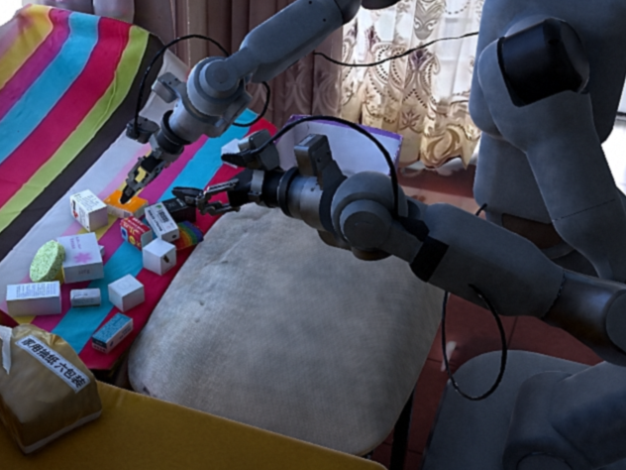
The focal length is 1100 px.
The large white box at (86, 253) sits 184cm from the camera.
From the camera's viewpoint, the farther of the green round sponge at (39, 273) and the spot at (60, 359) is the green round sponge at (39, 273).
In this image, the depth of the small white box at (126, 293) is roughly 178cm.
